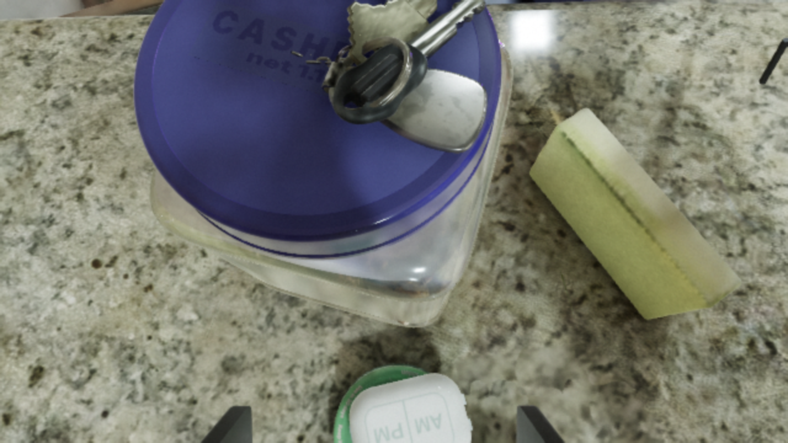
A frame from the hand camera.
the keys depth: 5 in
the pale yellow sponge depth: 10 in
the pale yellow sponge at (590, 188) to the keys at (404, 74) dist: 7 in
